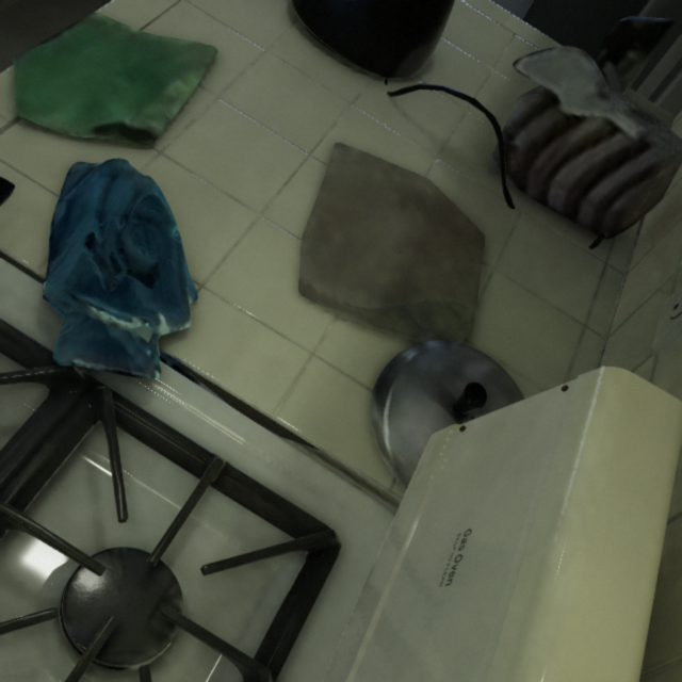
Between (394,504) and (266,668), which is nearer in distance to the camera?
(266,668)

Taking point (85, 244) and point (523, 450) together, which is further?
point (85, 244)

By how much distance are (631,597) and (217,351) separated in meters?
0.404

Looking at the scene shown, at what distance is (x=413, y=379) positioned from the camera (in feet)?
2.484

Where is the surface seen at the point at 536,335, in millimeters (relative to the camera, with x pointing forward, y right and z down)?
(867, 193, -6)

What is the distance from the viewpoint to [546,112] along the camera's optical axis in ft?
3.001

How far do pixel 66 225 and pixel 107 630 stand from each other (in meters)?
0.327

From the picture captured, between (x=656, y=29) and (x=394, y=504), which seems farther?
(x=656, y=29)

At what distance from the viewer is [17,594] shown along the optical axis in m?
0.598

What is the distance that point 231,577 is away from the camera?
2.173ft

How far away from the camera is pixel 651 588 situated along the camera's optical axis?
0.423 m

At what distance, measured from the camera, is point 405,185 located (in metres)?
0.911

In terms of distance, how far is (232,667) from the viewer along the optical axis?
617 mm

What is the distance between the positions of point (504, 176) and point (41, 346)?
52.9 centimetres

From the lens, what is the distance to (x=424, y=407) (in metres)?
0.742

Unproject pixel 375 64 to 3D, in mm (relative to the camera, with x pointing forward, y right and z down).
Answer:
(996, 39, -314)

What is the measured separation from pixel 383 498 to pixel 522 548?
0.277 metres
